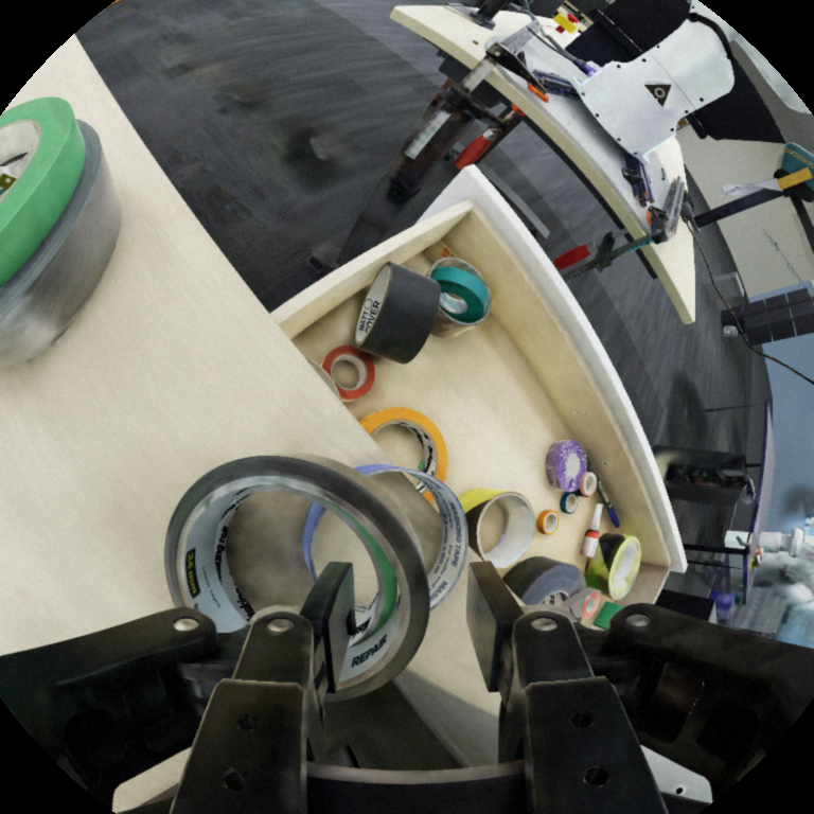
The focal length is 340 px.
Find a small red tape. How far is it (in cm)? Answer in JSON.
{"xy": [360, 360], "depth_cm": 32.7}
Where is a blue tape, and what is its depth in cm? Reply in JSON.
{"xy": [454, 560], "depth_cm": 17.6}
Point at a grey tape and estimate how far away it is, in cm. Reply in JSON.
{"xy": [83, 239], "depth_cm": 9.5}
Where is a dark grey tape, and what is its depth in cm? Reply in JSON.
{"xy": [386, 644], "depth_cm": 9.8}
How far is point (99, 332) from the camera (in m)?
0.13
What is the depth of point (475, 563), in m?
0.09
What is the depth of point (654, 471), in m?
0.40
